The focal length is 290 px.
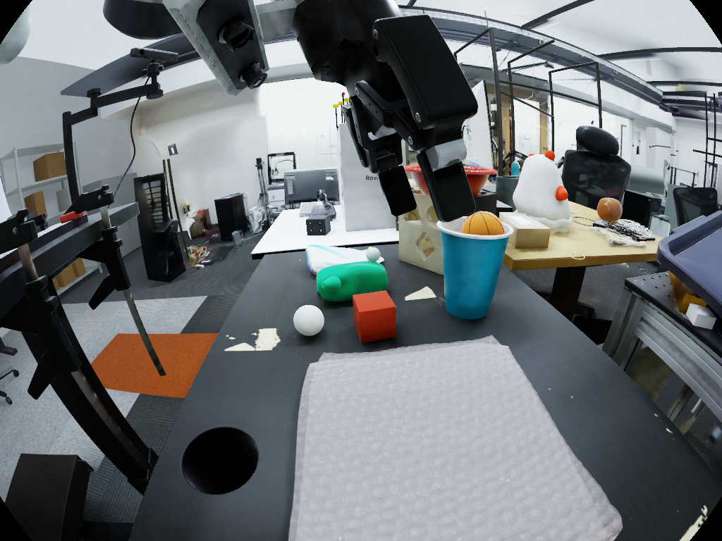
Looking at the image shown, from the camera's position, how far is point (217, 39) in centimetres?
11.5

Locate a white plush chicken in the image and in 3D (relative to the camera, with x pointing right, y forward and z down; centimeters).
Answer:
(540,201), at (45.1, 63.0, -17.5)

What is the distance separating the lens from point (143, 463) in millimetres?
241

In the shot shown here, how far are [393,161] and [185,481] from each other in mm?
314

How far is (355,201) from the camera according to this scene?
3.513 feet

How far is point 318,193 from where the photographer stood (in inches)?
51.21

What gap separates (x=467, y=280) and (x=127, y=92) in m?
0.971

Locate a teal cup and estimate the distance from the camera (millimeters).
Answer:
(477,277), 342 millimeters

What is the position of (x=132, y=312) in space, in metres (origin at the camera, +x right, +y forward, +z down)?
(-0.361, 0.364, 0.066)

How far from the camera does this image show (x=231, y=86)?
0.594ft

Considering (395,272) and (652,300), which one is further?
(395,272)

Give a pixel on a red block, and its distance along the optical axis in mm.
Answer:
(374,321), 336 mm

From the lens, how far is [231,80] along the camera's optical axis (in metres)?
0.171

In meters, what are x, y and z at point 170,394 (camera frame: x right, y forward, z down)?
(-0.939, 1.144, 0.609)

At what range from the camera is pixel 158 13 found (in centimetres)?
11.6

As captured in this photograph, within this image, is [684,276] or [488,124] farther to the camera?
[488,124]

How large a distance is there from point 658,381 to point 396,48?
85.6 cm

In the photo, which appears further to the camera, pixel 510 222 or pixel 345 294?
pixel 510 222

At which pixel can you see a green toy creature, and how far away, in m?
[337,282], 0.405 m

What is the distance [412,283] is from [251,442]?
13.82 inches

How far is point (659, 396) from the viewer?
803mm
